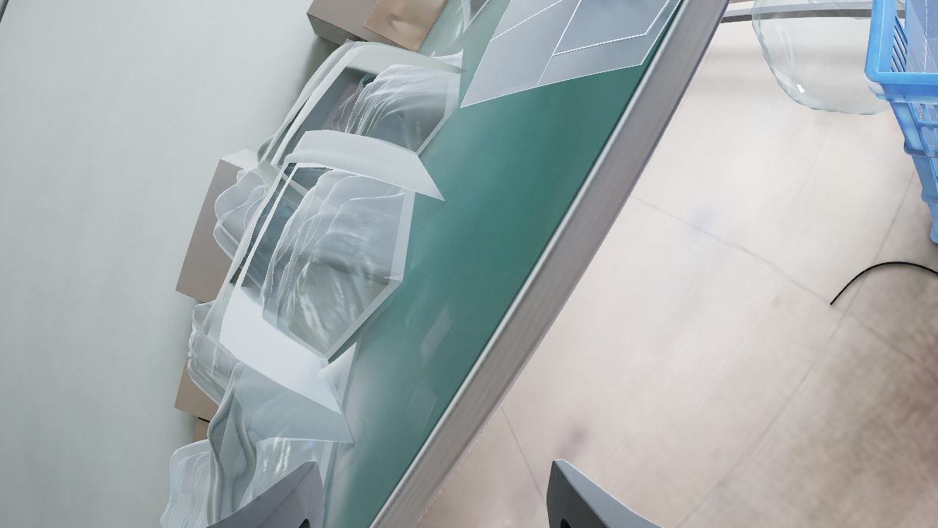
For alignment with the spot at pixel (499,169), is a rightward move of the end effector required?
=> yes
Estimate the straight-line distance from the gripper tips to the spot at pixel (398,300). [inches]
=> The gap between the jaw tips and the spot at pixel (398,300) is about 9.3in.
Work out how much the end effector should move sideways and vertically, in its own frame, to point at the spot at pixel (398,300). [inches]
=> In the end effector's frame, pointing the fingers straight at the spot at pixel (398,300) calls for a shift of 1.2in left and 1.6in down.
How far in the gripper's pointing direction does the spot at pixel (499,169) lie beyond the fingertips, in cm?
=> The forward distance from the fingertips along the gripper's axis to the spot at pixel (499,169) is 18.2cm.
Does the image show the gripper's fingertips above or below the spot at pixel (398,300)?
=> In the image, the gripper's fingertips are below the spot at pixel (398,300).
